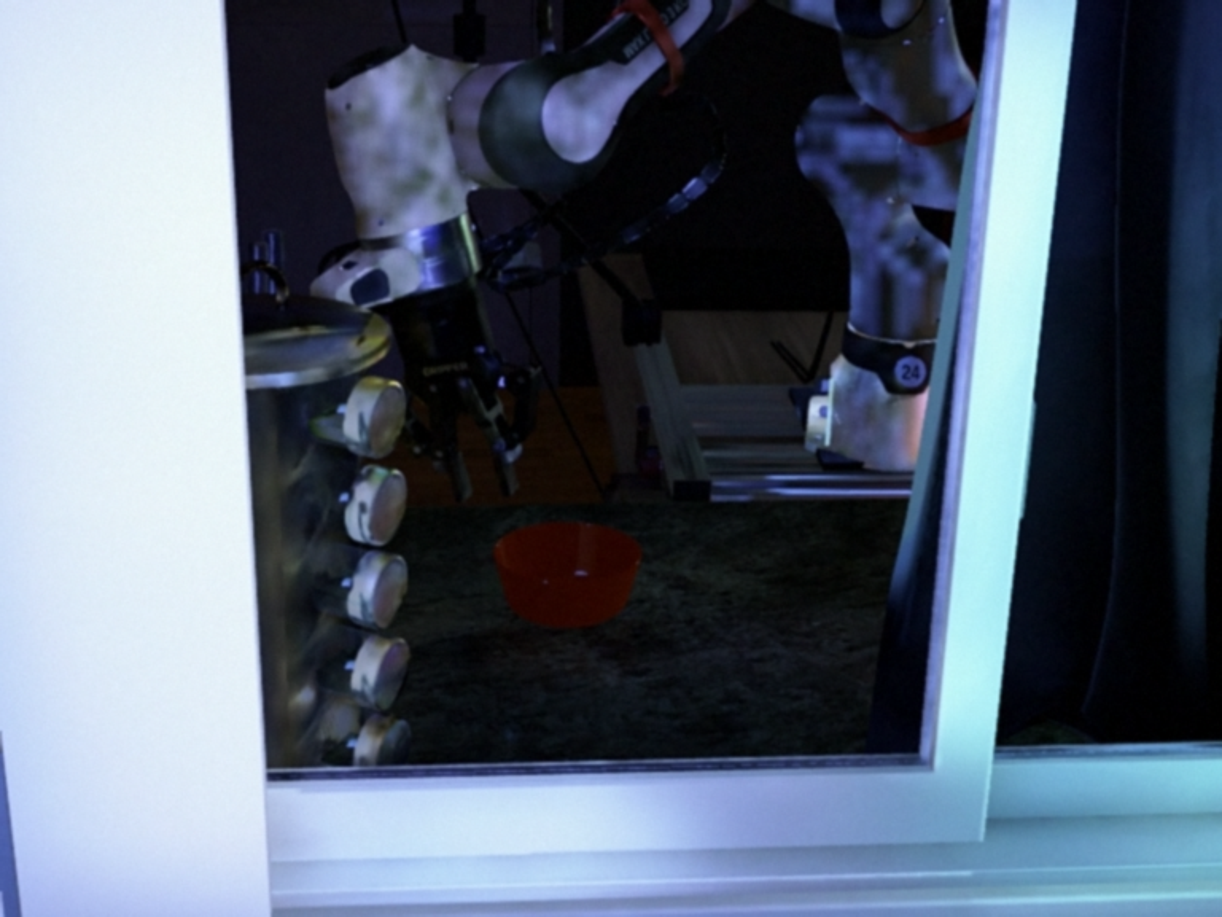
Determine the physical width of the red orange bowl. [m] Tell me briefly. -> Width-wise, the red orange bowl comes in at 0.11 m.
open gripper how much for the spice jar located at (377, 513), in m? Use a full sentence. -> The width across the spice jar located at (377, 513) works out to 0.06 m.
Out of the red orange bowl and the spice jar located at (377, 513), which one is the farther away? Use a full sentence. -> Of the red orange bowl and the spice jar located at (377, 513), the more distant from the viewpoint is the red orange bowl.
